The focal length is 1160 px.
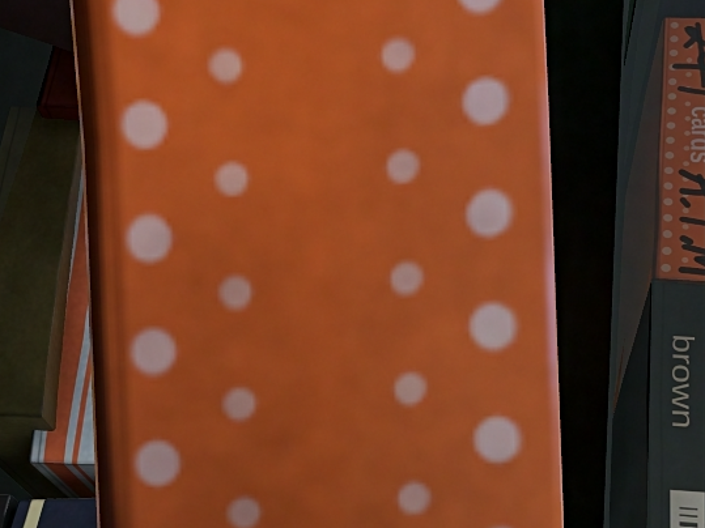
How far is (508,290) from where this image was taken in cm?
6.9

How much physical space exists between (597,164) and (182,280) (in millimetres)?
484

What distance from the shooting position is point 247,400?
69 millimetres

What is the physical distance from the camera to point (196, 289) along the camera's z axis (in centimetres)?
6.8

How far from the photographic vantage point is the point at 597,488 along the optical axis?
1.514 ft

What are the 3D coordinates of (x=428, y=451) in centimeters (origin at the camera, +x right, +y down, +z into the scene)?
(0.4, 1.1, 7.0)

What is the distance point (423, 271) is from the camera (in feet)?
0.225

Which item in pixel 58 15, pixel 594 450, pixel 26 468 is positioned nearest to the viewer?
pixel 58 15

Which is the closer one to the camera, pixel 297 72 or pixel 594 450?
pixel 297 72

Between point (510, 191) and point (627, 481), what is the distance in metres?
0.321

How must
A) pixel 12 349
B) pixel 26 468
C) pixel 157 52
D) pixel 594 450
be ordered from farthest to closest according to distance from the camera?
1. pixel 594 450
2. pixel 26 468
3. pixel 12 349
4. pixel 157 52

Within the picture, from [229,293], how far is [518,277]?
1.7 cm

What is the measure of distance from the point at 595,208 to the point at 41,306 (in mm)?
265

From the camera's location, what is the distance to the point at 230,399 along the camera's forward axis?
0.069m

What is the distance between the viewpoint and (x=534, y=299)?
0.226ft

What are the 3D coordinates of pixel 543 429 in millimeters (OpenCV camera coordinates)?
(11, 10, 70)

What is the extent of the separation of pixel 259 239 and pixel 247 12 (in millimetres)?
13

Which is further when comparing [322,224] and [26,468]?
[26,468]

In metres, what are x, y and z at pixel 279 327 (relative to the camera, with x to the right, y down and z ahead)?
(-0.004, 0.004, 0.069)

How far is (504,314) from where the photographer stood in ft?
0.226

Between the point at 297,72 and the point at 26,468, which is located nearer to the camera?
the point at 297,72

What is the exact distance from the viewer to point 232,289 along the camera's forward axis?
0.224 feet

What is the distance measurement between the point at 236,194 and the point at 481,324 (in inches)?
0.65
